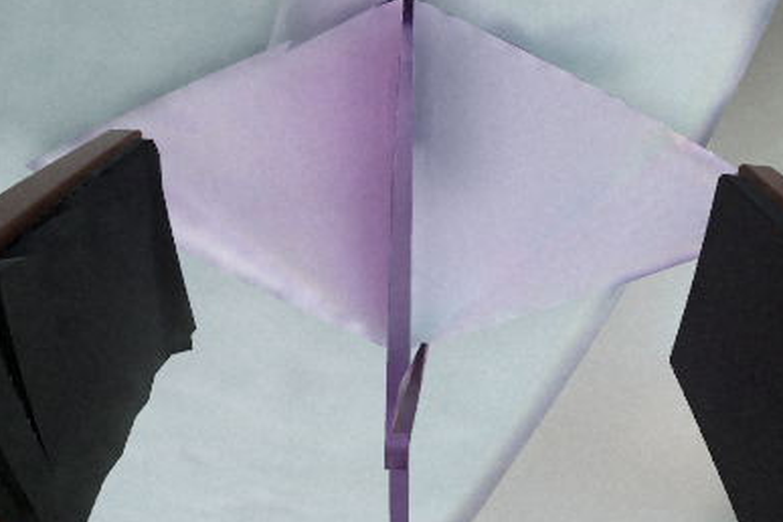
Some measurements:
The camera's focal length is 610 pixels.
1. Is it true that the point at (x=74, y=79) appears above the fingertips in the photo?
Yes.
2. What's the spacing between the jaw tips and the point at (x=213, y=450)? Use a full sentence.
The separation between the fingertips and the point at (x=213, y=450) measures 0.094 m.
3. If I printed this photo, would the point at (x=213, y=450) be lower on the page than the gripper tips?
Yes.
